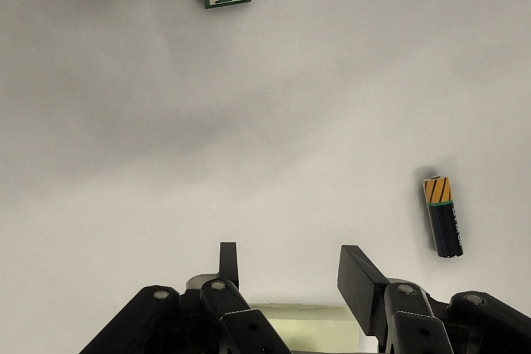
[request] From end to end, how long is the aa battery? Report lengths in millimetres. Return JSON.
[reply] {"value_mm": 51}
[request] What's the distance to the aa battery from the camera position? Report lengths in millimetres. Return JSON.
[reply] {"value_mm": 227}
